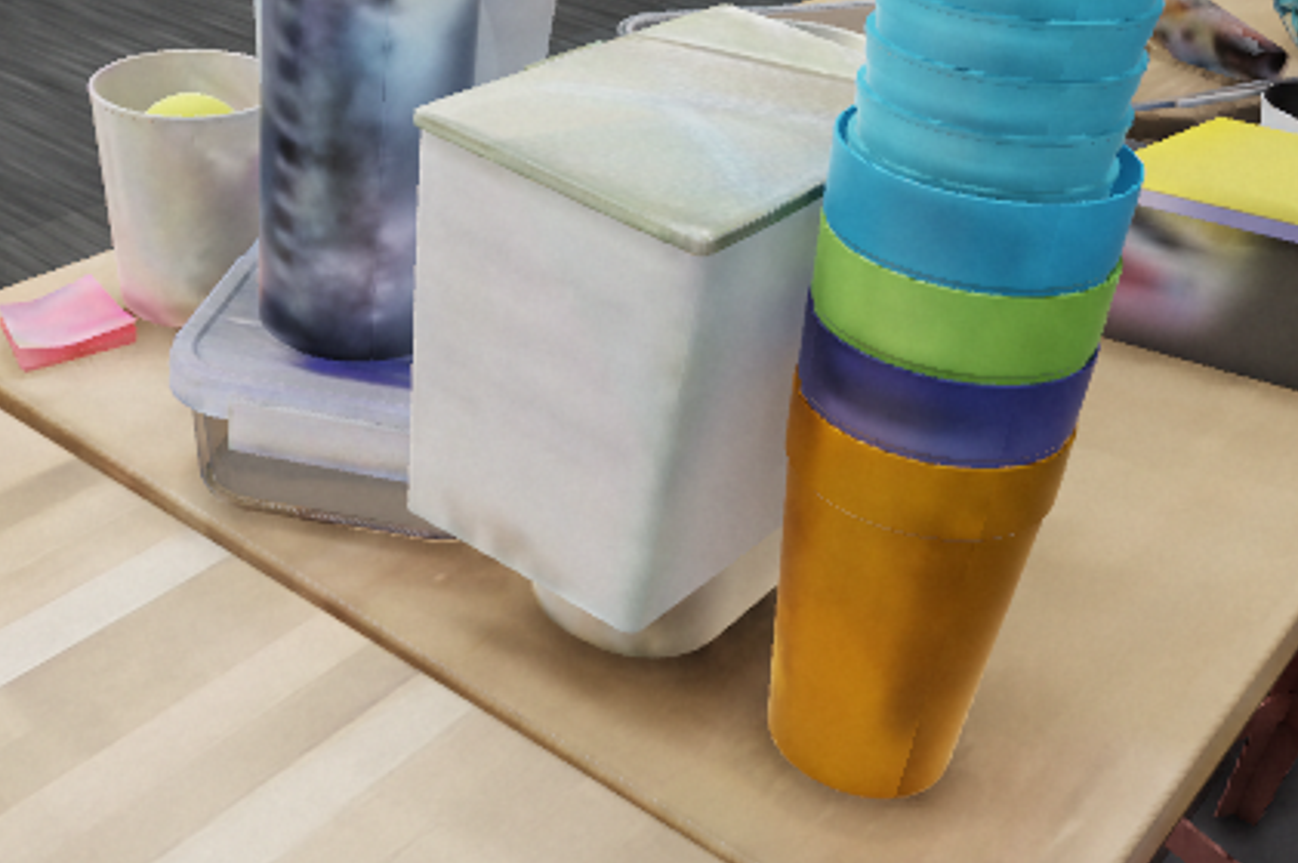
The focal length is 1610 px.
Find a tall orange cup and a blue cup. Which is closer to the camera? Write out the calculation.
Tall orange cup: pixel (877, 648), depth: about 52.3 cm
Blue cup: pixel (1055, 248), depth: about 44.4 cm
Comparison: 44.4 < 52.3
Answer: blue cup
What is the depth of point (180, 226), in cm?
80.1
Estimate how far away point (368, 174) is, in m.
0.639
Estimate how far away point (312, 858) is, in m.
0.526
